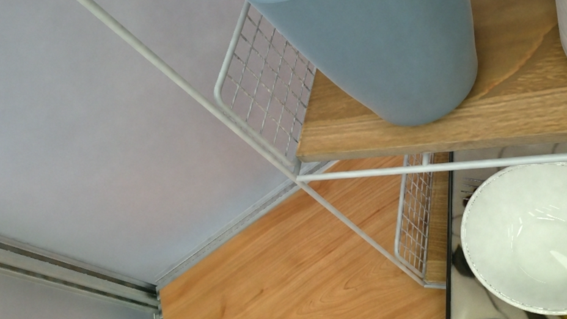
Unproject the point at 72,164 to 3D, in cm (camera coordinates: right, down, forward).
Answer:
(-22.9, 0.5, 49.7)

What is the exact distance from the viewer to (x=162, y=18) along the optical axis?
413 millimetres

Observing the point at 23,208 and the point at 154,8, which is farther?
the point at 23,208

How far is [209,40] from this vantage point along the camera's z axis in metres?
0.44

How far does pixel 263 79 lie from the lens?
1.618 ft

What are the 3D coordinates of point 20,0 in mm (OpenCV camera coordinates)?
(-212, -128, 370)

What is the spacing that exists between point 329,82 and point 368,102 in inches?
2.94

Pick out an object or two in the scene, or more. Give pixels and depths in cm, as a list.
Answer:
- wire shelf (525, 68): 19.7 cm
- bowl (563, 216): 35.6 cm

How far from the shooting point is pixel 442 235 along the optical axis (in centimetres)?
42.8

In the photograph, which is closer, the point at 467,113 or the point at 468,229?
the point at 467,113

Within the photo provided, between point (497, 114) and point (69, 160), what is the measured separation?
1.451 feet

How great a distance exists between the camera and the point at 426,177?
0.48m

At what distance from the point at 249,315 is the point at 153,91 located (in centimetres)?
27.9

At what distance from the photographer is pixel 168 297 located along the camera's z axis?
0.62 meters

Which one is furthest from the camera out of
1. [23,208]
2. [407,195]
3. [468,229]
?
[23,208]

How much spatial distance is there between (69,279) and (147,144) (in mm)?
219

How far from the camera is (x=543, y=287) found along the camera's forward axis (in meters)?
0.34

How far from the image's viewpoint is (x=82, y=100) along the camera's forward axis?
1.469 feet
